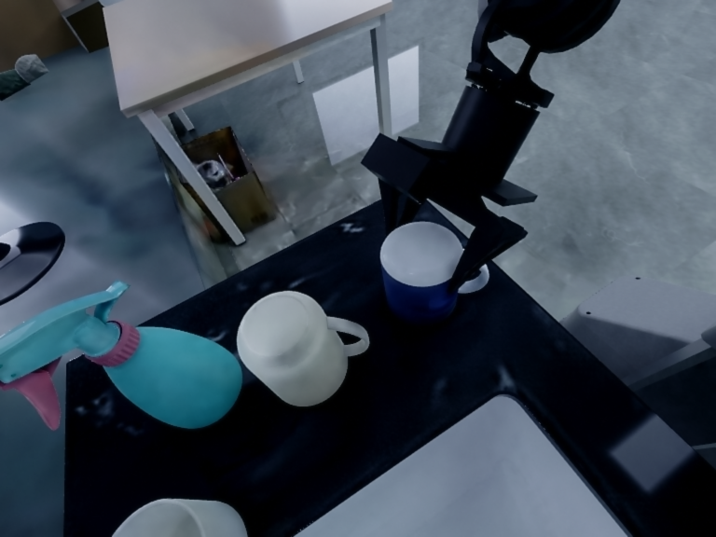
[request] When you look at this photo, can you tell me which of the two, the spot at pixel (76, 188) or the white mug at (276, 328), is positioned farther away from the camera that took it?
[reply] Depth comparison of the spot at pixel (76, 188) and the white mug at (276, 328): the farther is the spot at pixel (76, 188).
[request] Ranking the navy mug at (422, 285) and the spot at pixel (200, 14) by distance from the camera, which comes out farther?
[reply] Of the pair the navy mug at (422, 285) and the spot at pixel (200, 14), the one farther out is the spot at pixel (200, 14).
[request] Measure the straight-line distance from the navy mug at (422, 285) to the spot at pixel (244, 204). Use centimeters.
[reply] Straight-line distance, the navy mug at (422, 285) to the spot at pixel (244, 204): 142.6 cm.
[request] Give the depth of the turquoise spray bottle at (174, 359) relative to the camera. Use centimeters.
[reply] Seen from the camera, the turquoise spray bottle at (174, 359) lies at a depth of 25.9 cm.
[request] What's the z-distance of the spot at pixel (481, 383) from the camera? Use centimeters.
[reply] Relative to the camera, the spot at pixel (481, 383) sits at a depth of 30.8 cm.
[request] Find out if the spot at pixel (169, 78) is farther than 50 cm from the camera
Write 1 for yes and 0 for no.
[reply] 1
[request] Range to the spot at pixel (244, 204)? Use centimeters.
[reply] The z-distance from the camera to the spot at pixel (244, 204) is 153.1 cm.
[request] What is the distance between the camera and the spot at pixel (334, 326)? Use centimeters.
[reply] The depth of the spot at pixel (334, 326) is 27.7 cm.
